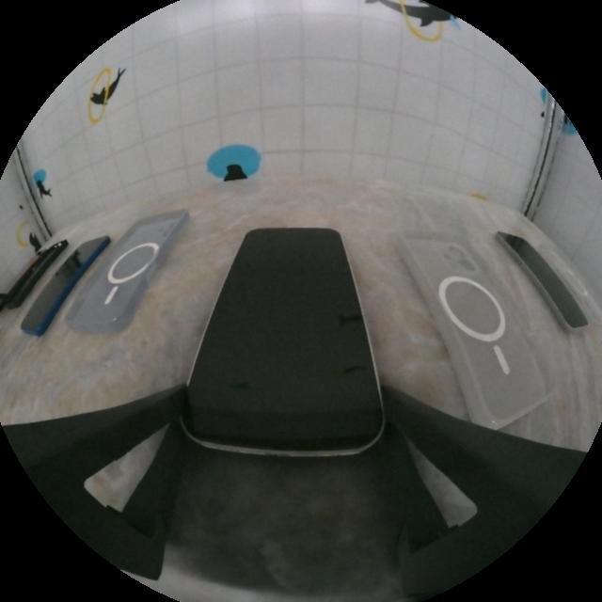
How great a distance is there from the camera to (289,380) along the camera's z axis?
7.5 cm

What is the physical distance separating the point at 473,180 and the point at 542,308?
32.2 cm

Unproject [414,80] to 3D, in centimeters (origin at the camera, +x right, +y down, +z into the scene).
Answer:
(17.0, -33.1, 18.5)

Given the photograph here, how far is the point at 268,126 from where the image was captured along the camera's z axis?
258 mm

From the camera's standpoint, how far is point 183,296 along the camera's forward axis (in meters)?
0.127

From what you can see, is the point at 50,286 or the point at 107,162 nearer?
the point at 50,286

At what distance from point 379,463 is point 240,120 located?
39.4 centimetres

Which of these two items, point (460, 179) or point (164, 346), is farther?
point (460, 179)

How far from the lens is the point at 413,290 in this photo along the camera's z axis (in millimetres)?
127

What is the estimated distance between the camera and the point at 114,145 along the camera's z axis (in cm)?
22.9

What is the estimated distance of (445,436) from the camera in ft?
0.111

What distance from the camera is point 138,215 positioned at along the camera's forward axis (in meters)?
0.238

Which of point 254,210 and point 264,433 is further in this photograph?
point 254,210

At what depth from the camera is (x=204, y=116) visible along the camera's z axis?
0.766 feet

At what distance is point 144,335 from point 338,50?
399mm

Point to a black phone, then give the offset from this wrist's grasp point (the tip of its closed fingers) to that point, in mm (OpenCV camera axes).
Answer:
[268, 391], offset (-4, -7, -7)

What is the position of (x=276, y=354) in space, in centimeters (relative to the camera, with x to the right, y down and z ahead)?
(-0.9, 2.0, 8.3)

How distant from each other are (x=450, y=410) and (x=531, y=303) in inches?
5.61
